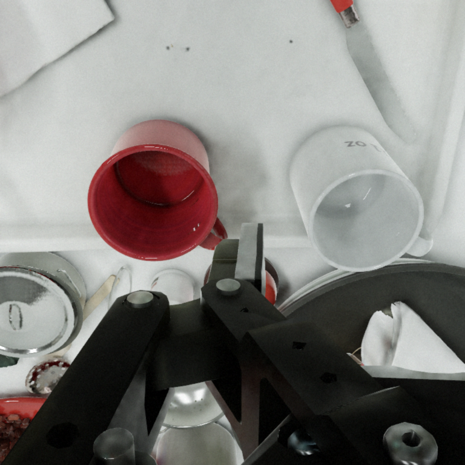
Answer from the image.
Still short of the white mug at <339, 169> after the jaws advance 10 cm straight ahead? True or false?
True
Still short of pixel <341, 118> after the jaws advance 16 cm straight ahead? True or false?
True
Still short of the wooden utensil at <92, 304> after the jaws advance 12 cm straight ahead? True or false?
True
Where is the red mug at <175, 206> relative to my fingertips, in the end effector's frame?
Left by 10.7 cm, then down by 9.7 cm, then forward by 28.1 cm
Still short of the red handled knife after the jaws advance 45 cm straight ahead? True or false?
False
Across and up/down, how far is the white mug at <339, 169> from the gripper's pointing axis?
Right by 2.0 cm, then down by 3.9 cm
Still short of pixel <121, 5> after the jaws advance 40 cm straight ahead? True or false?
False
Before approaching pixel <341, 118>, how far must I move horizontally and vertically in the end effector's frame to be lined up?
Right by 3.0 cm, then down by 2.2 cm
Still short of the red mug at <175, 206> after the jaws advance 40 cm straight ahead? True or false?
False
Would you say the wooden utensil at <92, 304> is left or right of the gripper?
Left
